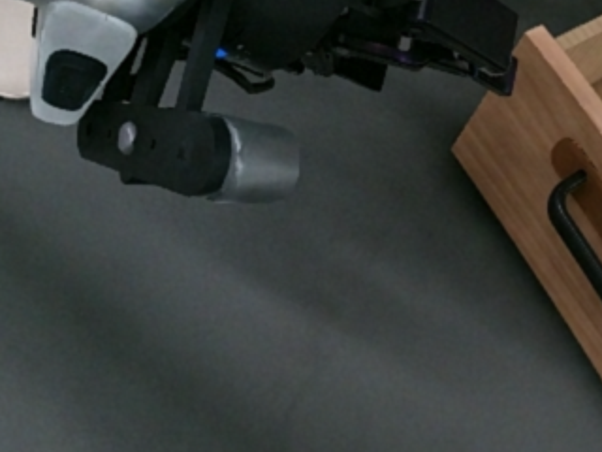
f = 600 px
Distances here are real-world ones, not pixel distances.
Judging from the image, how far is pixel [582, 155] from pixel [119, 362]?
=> around 331 mm
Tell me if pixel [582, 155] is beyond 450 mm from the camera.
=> no
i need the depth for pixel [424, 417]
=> around 409 mm
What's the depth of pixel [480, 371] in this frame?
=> around 422 mm
